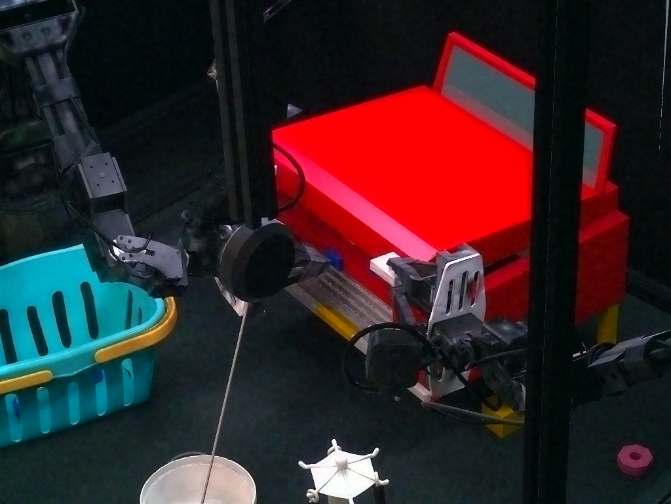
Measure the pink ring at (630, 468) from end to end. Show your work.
Actual span ≈ 3.6 cm
Edge pixels: (618, 463), (652, 457)
Apparent span = √((652 − 618)² + (463 − 457)²) = 35 px
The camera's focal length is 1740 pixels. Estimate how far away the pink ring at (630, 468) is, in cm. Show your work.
Depth = focal length × actual span / apparent span = 1740 × 3.6 / 35 = 179.0 cm
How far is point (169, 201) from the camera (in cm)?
224.5
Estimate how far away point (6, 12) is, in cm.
180.4
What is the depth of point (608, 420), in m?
1.881
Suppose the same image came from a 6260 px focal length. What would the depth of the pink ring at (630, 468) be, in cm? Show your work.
Depth = focal length × actual span / apparent span = 6260 × 3.6 / 35 = 643.9 cm
